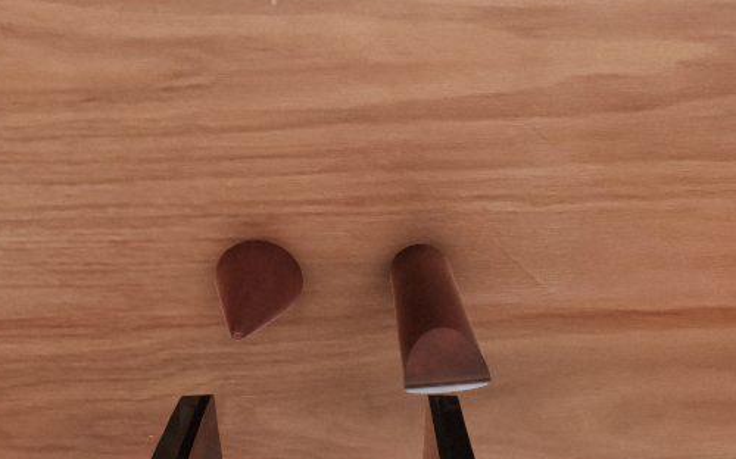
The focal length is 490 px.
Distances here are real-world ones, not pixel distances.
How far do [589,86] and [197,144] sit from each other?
159 millimetres

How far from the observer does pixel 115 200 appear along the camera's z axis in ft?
0.680

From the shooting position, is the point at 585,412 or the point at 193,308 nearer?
the point at 193,308

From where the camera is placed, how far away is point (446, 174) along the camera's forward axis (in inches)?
8.08

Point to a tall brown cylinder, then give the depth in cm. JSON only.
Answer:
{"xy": [424, 309], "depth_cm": 17.0}

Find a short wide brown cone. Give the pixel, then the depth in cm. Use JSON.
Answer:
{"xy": [256, 293], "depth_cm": 19.6}

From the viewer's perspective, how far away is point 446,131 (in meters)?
0.198

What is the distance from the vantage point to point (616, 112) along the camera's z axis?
19.6cm

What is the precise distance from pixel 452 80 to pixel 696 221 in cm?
12.6

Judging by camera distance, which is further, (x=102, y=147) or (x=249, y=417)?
(x=249, y=417)

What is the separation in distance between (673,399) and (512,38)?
0.660 ft

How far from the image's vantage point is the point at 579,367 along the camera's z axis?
9.68 inches

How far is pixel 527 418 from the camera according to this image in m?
0.259

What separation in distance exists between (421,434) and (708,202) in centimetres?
17.6

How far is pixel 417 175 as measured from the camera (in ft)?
0.673

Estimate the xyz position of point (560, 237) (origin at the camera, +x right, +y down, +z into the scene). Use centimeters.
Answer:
(8.5, 0.3, 21.8)

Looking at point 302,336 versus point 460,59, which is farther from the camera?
point 302,336

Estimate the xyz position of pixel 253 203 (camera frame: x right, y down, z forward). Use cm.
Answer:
(-4.9, -1.1, 20.9)

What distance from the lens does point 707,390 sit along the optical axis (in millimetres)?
253
